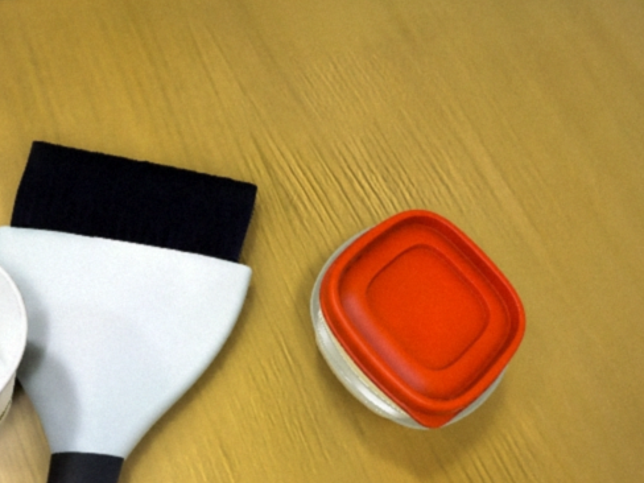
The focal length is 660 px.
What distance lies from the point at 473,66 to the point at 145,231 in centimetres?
35.4

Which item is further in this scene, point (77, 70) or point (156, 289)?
point (77, 70)

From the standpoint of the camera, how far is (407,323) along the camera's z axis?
0.377 metres

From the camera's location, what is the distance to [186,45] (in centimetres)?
52.3

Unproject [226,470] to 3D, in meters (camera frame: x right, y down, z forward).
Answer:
(-0.055, 0.133, 0.392)

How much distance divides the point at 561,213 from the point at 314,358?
264mm

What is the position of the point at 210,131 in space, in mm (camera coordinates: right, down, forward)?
(-81, -81, 494)

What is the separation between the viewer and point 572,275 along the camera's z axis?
1.746ft

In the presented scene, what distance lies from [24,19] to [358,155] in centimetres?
26.1

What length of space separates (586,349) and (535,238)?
0.097 meters

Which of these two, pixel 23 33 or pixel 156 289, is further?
pixel 23 33

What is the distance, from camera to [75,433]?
0.355 m

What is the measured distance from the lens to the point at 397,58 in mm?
585

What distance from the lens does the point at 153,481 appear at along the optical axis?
38.0 cm

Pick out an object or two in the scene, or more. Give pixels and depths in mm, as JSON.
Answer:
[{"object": "white brush", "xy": [145, 300], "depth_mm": 393}, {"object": "red lid", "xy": [466, 333], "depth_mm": 386}]

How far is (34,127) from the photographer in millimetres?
456

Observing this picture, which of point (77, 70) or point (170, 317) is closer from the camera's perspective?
point (170, 317)

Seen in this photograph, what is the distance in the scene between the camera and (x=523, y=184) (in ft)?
1.843
